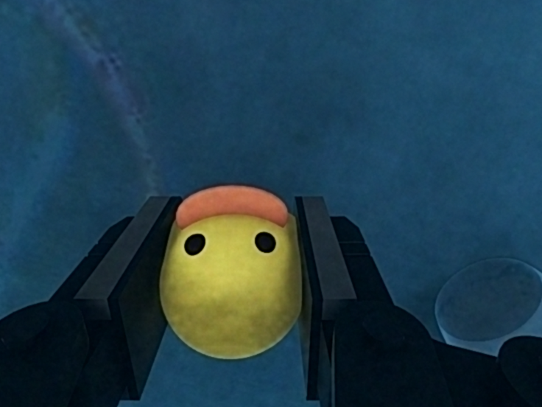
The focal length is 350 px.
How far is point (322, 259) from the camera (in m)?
0.059
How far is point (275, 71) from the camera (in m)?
0.149
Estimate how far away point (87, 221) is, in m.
0.175
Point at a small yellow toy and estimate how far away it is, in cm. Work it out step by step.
Position in the image: (212, 262)
Endpoints: (230, 185), (230, 359)
Apparent size = 359 - 185 = 174 px
True size ≈ 3.1 cm
Distance = focal length * true size / apparent size = 350 * 3.1 / 174 = 6.2 cm
